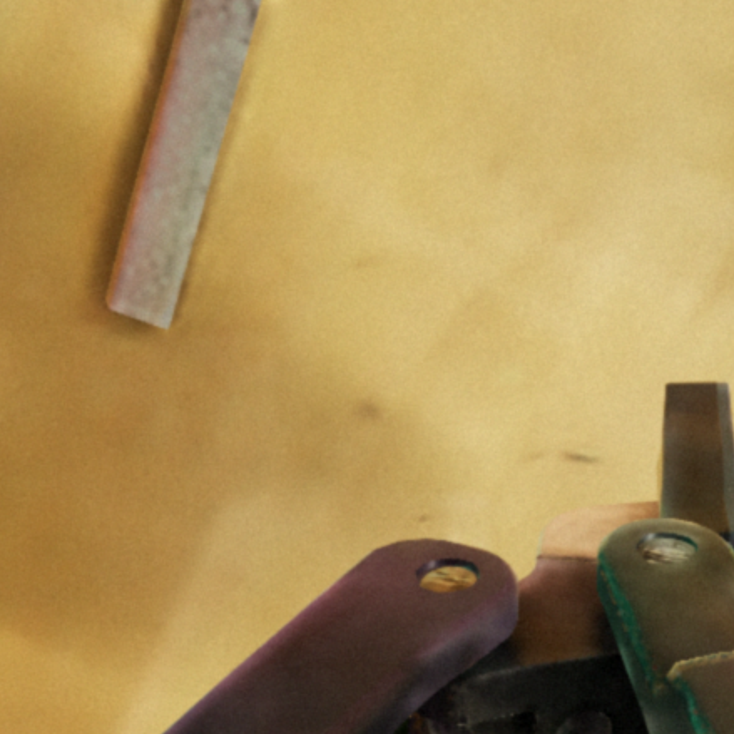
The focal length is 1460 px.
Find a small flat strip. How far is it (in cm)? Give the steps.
Pixel: (169, 201)
Endpoints: (148, 134), (218, 152)
Size in the image = sqrt((218 - 148)**2 + (152 - 134)**2) = 72 px
Physical size ~ 1.1 cm
Distance from the camera = focal length * physical size / size in the image = 1460 * 1.1 / 72 = 22.3 cm
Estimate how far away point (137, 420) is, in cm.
25.1
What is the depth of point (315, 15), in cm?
22.0
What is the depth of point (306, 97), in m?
0.226
